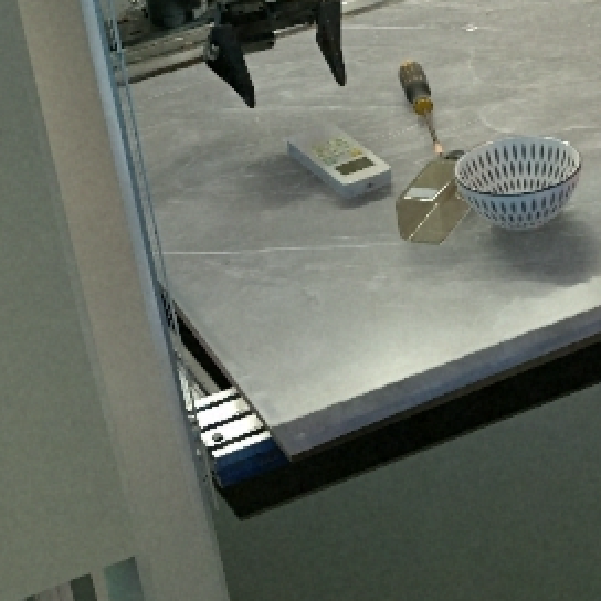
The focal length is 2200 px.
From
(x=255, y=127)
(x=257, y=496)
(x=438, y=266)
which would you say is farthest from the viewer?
(x=255, y=127)

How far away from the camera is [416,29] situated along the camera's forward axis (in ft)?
7.82

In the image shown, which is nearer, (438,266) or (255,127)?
(438,266)

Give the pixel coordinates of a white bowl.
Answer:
(515,182)

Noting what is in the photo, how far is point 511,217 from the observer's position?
6.293 ft

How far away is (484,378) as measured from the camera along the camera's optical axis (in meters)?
1.77

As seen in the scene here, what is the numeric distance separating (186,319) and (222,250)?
0.368ft

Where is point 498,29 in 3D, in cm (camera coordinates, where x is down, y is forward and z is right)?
(-29.1, 235.1, 21.3)

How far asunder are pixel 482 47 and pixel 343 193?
1.138ft

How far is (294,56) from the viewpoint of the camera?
2.37m

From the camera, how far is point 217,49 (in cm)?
212.4

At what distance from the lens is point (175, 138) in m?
2.23

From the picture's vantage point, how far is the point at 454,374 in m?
1.78

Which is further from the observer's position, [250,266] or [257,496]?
[250,266]

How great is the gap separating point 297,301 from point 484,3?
64.2 cm

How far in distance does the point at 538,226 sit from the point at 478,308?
13.7 centimetres

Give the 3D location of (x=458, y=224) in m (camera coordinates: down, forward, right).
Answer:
(-0.069, 1.986, 0.143)

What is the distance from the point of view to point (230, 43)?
2097 millimetres

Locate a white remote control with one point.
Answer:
(350, 177)
